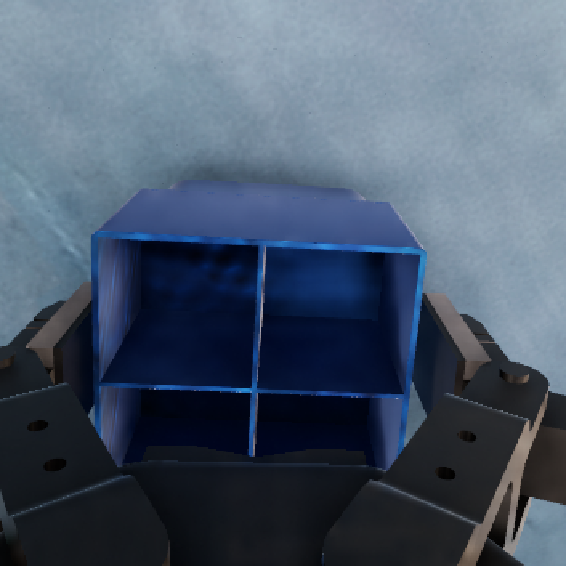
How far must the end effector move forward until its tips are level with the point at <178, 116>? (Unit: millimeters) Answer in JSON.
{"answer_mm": 28}
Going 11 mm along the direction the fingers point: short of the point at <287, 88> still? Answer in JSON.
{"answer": true}
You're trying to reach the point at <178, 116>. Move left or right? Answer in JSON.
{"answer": "left"}
